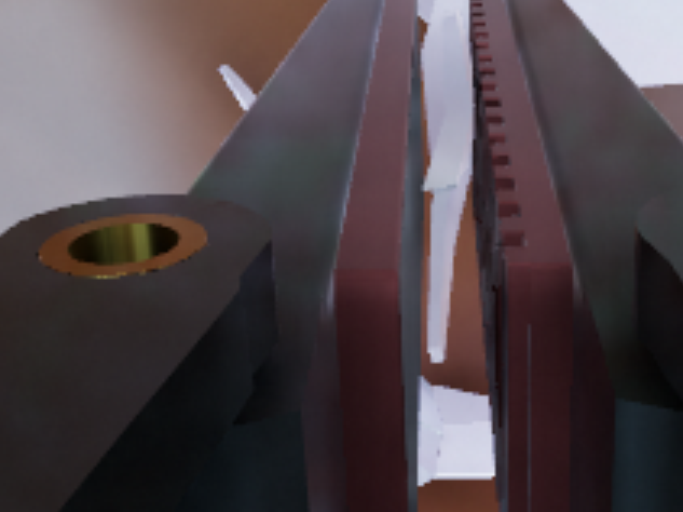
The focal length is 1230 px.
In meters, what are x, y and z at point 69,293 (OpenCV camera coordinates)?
(-0.009, 0.001, 0.042)

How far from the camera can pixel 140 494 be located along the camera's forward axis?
34 mm

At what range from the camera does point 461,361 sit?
225 mm

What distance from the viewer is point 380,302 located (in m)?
0.06

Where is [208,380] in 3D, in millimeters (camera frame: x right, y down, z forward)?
(-4, 4, 39)

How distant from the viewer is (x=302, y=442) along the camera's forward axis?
0.142 feet

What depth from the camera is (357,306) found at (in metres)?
0.06

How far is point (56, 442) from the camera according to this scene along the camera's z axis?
0.03 meters

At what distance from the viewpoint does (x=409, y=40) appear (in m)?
0.10

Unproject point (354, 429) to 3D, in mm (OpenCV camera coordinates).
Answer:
(1, 8, 59)

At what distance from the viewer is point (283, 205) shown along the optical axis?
63 mm

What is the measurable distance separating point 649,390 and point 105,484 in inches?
0.78

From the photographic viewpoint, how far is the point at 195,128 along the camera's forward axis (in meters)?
0.20
